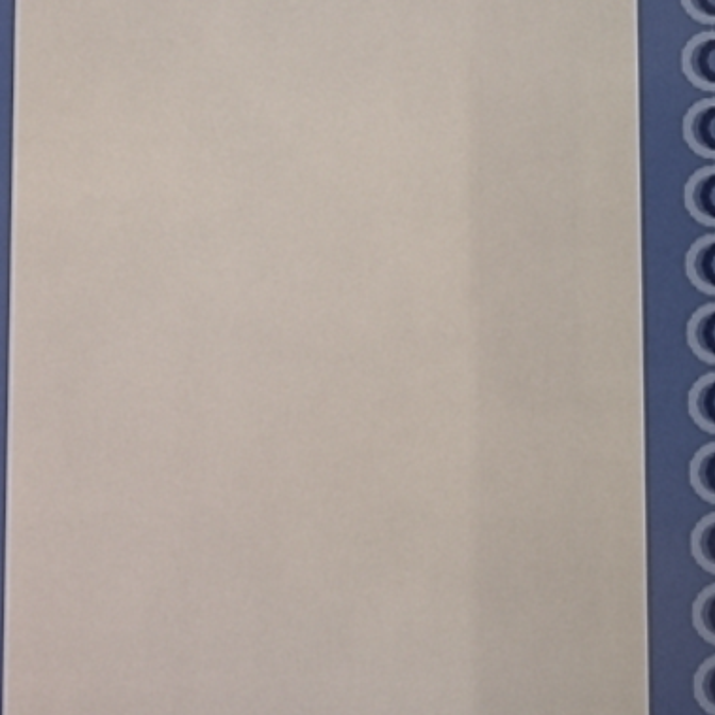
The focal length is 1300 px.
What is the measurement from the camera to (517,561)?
0.049 metres

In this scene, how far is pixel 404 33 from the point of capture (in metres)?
0.049

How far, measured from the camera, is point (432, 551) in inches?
1.91

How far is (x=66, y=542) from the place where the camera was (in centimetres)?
4.8

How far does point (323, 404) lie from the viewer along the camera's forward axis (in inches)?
1.91

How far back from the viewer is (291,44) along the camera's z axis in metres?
0.049

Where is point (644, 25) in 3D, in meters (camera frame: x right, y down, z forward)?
(0.011, -0.013, 0.049)

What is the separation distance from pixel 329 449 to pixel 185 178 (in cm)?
1.2

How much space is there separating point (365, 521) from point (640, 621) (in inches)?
0.43

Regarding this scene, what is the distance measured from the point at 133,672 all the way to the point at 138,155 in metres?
0.019

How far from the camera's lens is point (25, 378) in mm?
48

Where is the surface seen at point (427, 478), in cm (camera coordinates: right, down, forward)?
(0.3, 0.4, 4.9)

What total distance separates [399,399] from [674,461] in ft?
0.035

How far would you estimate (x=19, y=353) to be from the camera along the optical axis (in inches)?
1.91

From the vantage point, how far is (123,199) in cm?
4.9

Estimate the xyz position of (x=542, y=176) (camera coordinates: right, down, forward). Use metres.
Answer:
(0.007, -0.007, 0.049)
